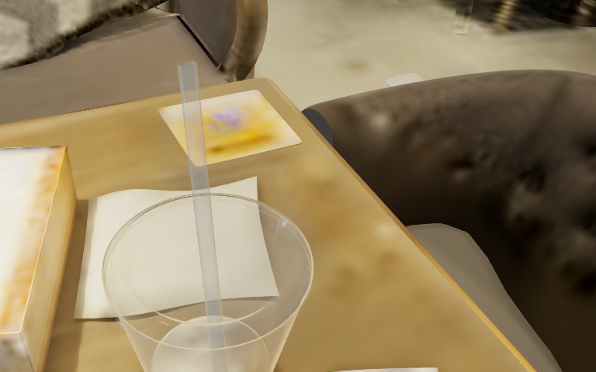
Is the point at <58, 291> set back farther from the camera than the yellow flat rectangle seen at <240, 123>? (Y/N)
=> N
Checking: how far is the clear drinking straw seen at <209, 241> from my camera right now (cm)? A rough figure will do. Tell me briefly.
=> 28 centimetres or so.
whats closer to the camera the point at <1, 287> or the point at <71, 207>
Tell me briefly.
=> The point at <1, 287> is closer to the camera.
The point at <130, 8> is how far from the camera (cm)? A rough figure will do. Tell me briefly.
=> Roughly 111 centimetres.
Depth-wise, the point at <14, 175> or the point at <251, 153>: which comes first? Tell me briefly.
=> Closer: the point at <14, 175>
distance from camera to the point at <33, 358> (cm)? A rough figure will do. Tell me briefly.
=> Roughly 33 centimetres.
Based on this photo, what's the distance between the yellow flat rectangle seen at <240, 123> and the clear drinking straw seen at <209, 241> (cm)? A rough figure will do. Tell me briefly.
=> Somewhere around 30 centimetres.
